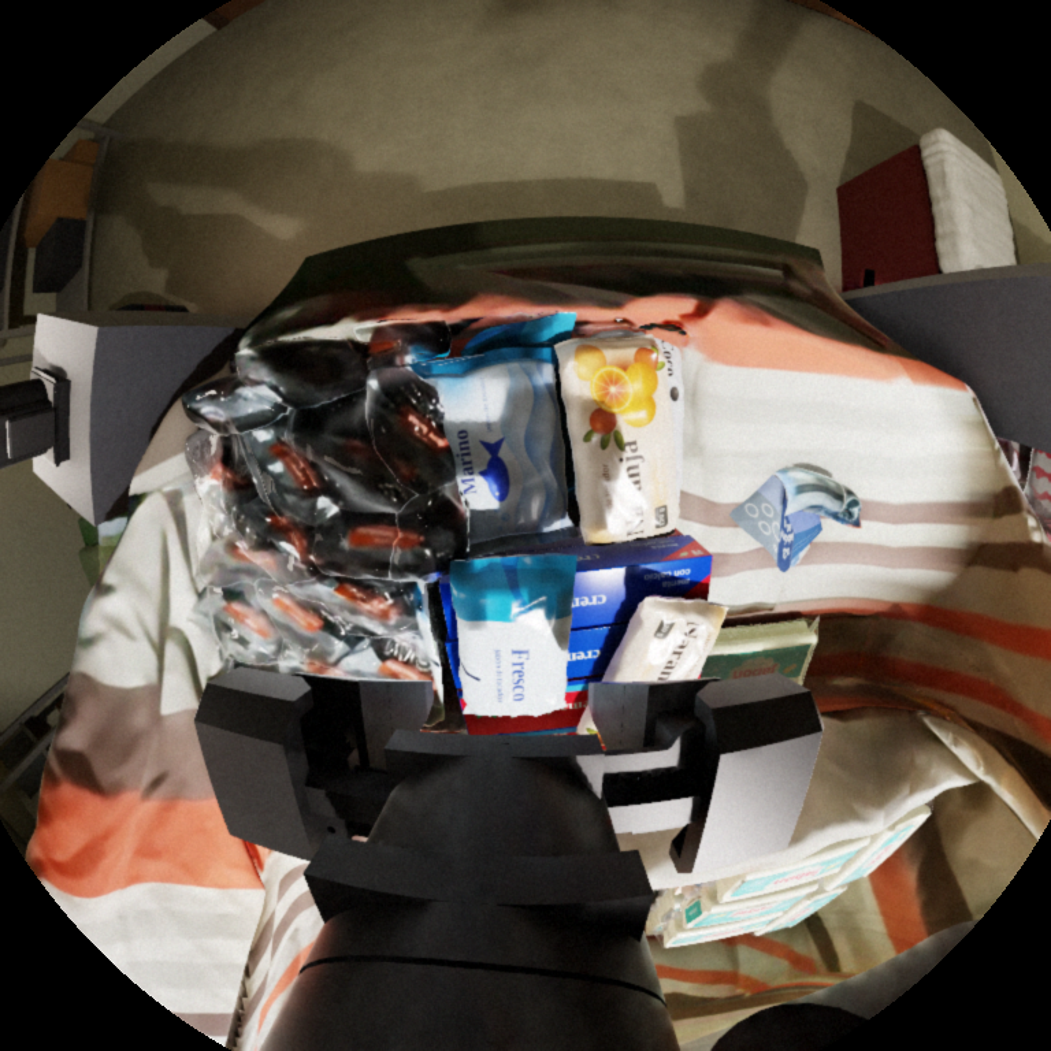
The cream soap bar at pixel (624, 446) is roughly 5.5 cm across.
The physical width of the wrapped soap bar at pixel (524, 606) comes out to 5.5 cm.
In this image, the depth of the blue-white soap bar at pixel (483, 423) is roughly 20.8 cm.
